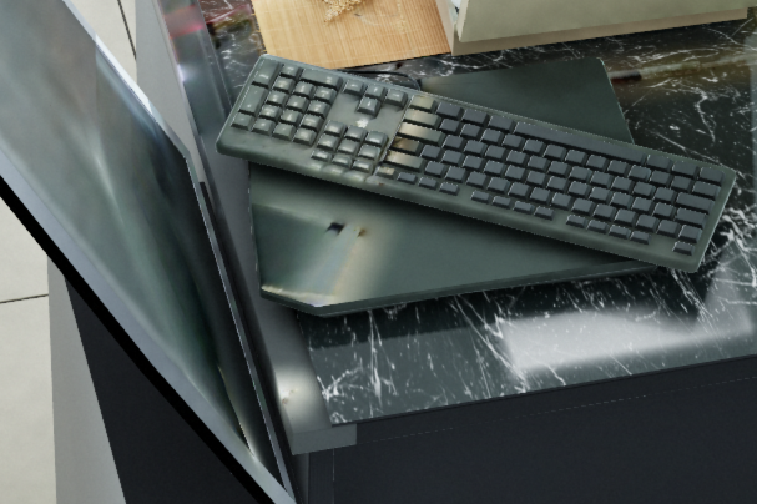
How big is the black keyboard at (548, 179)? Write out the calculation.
Physical size ≈ 43.7 cm
Opposite edges: (235, 102), (718, 222)
Size in pixels = sqrt((718 - 235)^2 + (222 - 102)^2) = 498 px
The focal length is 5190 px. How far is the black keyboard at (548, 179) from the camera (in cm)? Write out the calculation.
Depth = focal length * physical size / size in pixels = 5190 * 43.7 / 498 = 455.4 cm
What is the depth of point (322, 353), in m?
4.390
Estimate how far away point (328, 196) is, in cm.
448.2
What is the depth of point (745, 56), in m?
4.646
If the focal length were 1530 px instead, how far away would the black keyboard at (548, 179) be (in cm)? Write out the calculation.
Depth = focal length * physical size / size in pixels = 1530 * 43.7 / 498 = 134.3 cm
